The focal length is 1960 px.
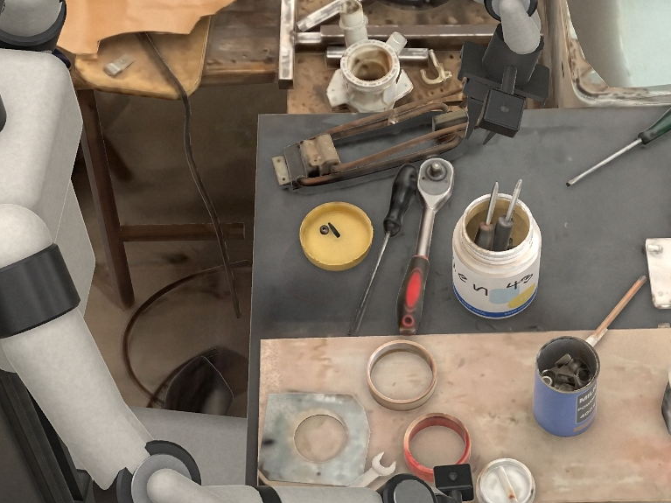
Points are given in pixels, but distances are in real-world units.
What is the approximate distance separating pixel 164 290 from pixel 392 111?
0.873 meters

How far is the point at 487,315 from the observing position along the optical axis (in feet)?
7.824

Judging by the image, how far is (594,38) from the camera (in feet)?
10.331

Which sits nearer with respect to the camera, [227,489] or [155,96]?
[227,489]

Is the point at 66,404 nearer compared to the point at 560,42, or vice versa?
the point at 66,404

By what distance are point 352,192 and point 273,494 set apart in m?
0.670

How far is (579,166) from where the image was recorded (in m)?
2.503

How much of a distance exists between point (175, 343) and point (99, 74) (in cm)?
74.0

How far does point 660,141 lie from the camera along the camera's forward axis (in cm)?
251.6

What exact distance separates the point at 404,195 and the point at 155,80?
42.8 cm

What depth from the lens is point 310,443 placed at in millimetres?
2320

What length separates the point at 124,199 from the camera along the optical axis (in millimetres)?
3453

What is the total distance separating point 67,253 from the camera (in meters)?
2.162

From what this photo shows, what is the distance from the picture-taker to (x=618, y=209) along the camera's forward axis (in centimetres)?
246.9

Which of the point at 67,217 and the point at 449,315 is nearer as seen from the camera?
the point at 67,217

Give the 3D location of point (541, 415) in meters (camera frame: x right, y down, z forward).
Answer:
(0.241, 0.192, 2.288)

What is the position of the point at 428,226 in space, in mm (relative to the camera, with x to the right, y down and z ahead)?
(116, -32, 2448)
